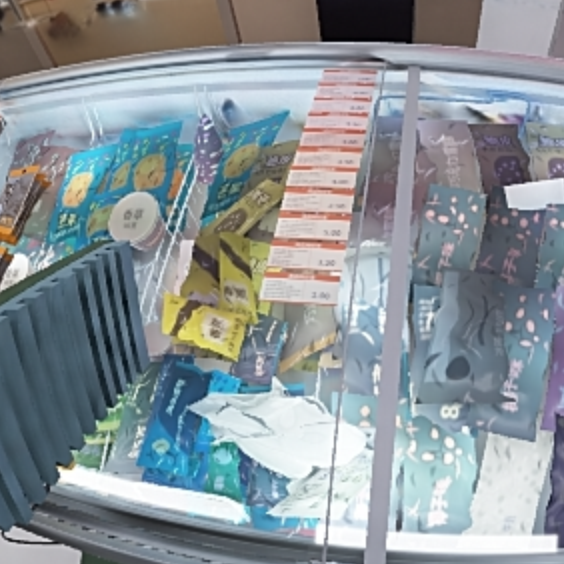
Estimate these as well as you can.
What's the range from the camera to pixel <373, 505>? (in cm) Close to 42.9 cm.
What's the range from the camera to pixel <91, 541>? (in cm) It's roughly 45.7 cm from the lens.
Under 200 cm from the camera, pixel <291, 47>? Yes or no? Yes
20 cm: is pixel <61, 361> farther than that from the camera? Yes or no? No
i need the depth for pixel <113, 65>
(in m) Around 0.866 m.
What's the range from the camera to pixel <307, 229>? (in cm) Around 56.8 cm.
